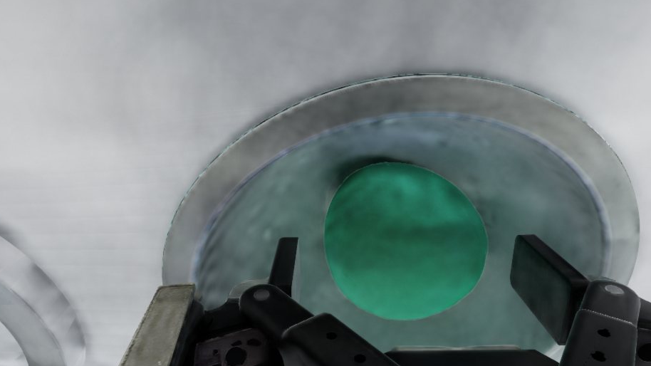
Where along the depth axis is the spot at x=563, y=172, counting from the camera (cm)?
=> Around 13.6 cm
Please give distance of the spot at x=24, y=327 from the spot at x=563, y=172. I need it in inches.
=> Around 7.2 in
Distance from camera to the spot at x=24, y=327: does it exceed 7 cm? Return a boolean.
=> True
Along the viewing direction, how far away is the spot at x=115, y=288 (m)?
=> Around 0.145 m
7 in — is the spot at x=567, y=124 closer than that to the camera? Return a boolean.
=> True
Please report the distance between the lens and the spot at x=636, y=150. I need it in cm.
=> Around 12.1 cm
